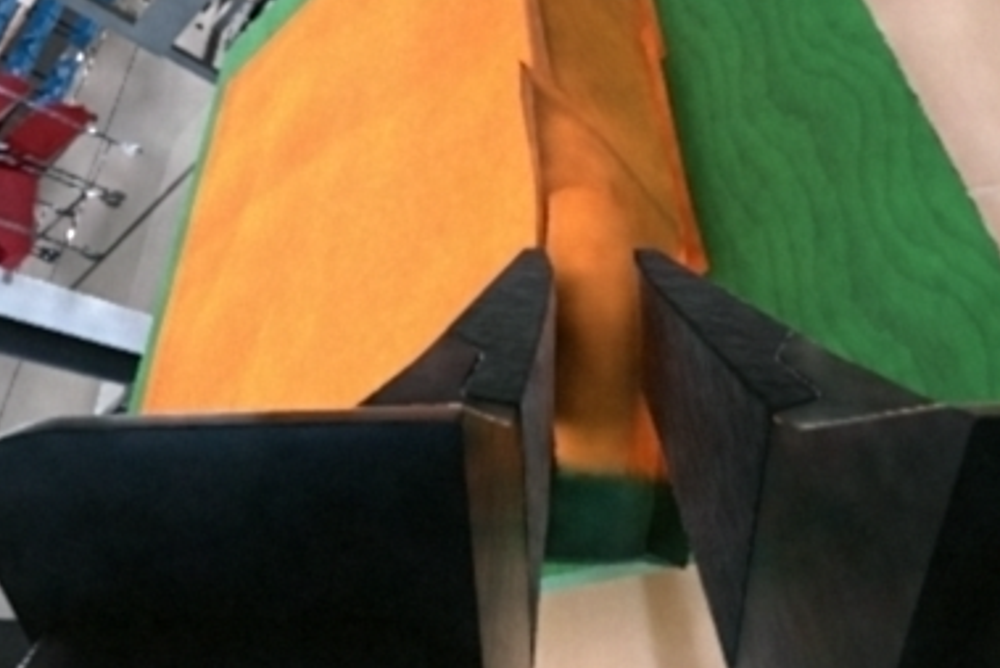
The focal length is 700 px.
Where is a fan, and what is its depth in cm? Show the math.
Position in the image: (51, 334)
Edge pixels: (23, 361), (43, 282)
Size in the image = √((43 - 23)² + (361 - 282)²) = 81 px
True size ≈ 15.8 cm
Distance from the camera = focal length × true size / size in the image = 700 × 15.8 / 81 = 136.5 cm
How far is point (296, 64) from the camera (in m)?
0.448
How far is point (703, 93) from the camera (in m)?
0.205
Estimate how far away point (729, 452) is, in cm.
7.1
